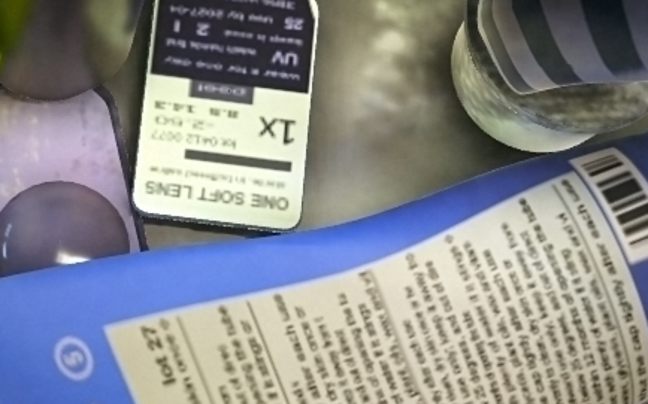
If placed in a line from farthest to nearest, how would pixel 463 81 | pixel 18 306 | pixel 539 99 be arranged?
pixel 463 81
pixel 539 99
pixel 18 306

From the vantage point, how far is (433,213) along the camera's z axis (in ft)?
1.02

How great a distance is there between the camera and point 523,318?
30.9cm

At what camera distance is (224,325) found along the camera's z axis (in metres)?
0.30

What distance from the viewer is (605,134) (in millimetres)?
351

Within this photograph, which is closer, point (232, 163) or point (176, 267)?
point (176, 267)

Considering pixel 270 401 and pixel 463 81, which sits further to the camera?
pixel 463 81

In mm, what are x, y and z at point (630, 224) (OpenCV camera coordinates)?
(49, 4, 310)

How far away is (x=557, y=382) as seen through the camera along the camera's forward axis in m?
0.31

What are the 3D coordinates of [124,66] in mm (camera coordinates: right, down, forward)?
(-35, -24, 339)

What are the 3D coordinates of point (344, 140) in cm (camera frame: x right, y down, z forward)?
(0.4, -1.1, 34.3)

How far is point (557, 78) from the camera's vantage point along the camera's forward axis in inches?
11.46

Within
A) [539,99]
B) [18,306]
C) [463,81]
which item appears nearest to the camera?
[18,306]

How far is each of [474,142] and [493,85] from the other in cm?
3.0

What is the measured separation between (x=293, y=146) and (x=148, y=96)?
2.6 centimetres

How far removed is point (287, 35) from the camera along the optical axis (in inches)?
13.34

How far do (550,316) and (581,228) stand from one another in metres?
0.01

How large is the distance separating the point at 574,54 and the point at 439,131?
66 millimetres

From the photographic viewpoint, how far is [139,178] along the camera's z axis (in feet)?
1.08

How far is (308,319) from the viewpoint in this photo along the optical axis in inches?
12.00

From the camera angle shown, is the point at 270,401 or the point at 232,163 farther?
the point at 232,163

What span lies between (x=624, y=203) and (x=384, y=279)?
41mm

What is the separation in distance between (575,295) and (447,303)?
0.068 ft
